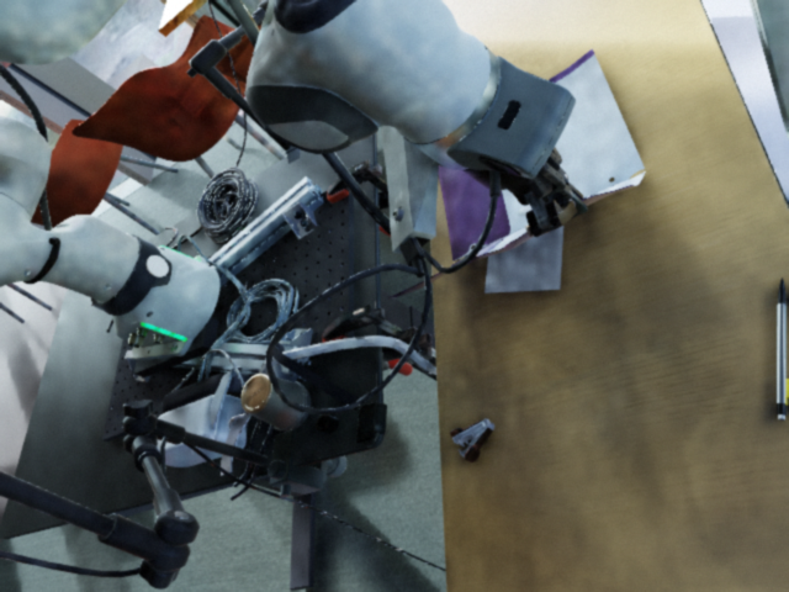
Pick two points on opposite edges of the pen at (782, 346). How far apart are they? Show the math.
Actual span ~ 14.9 cm
Opposite edges: (782, 277), (782, 420)
Apparent span = 420 - 277 = 143 px
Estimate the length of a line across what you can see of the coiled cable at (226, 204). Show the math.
Actual span ~ 14.5 cm
Opposite edges: (210, 237), (243, 172)
Apparent span = sqrt((243 - 210)**2 + (237 - 172)**2) = 73 px
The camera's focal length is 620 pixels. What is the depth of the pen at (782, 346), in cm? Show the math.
Distance from the camera = focal length * actual span / apparent span = 620 * 14.9 / 143 = 64.6 cm
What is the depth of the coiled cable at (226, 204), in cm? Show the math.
Distance from the camera = focal length * actual span / apparent span = 620 * 14.5 / 73 = 123.2 cm
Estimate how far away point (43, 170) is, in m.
0.848
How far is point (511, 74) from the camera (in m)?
0.439
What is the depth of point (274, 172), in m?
1.198
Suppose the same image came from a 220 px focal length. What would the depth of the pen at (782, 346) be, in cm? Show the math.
Distance from the camera = focal length * actual span / apparent span = 220 * 14.9 / 143 = 22.9 cm
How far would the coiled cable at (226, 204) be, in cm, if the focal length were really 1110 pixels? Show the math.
Distance from the camera = focal length * actual span / apparent span = 1110 * 14.5 / 73 = 220.5 cm
